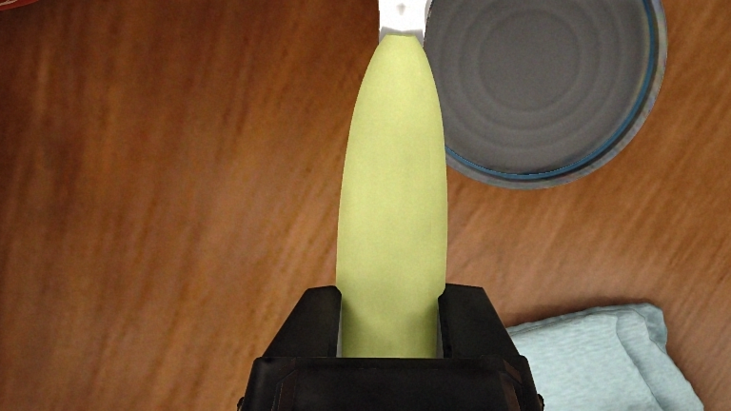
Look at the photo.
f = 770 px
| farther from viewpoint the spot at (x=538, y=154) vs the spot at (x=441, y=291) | The spot at (x=538, y=154) |
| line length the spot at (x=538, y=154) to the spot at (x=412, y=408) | 0.129 meters |
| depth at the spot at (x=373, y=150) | 0.144 meters |
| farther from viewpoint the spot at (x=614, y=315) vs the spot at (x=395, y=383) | The spot at (x=614, y=315) |
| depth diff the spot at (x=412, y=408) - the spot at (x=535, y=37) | -0.105 meters |
